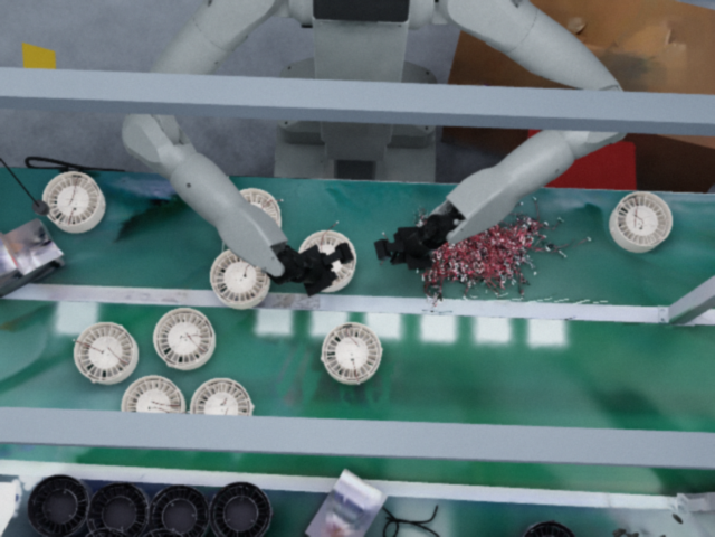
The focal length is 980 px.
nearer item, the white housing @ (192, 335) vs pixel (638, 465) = Pixel (638, 465)
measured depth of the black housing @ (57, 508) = 2.25 metres
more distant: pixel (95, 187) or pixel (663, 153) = Pixel (663, 153)
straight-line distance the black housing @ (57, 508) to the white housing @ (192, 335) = 0.50 metres
